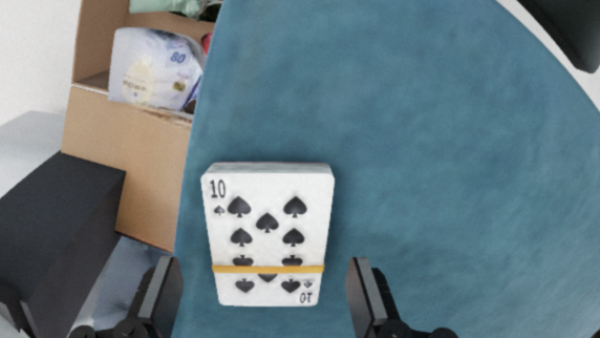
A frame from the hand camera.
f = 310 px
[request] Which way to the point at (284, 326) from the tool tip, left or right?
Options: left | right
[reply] right
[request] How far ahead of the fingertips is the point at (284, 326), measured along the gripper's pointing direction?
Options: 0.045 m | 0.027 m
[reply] 0.027 m
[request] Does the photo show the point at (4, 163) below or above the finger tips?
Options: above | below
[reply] above
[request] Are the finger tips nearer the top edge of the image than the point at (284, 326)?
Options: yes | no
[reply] yes
